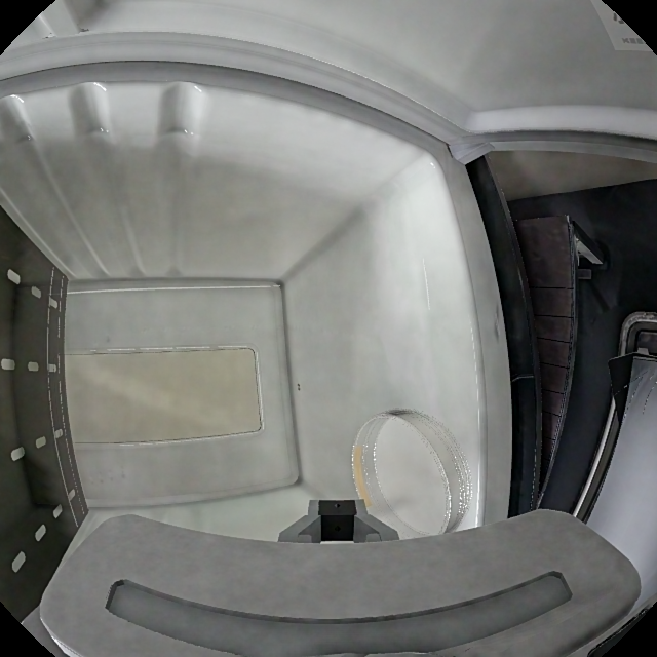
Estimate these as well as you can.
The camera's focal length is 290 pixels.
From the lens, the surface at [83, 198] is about 5.0 inches away.
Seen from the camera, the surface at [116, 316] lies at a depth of 10.7 inches.
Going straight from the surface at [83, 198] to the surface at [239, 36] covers 5.6 inches.
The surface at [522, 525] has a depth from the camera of 3.2 inches.
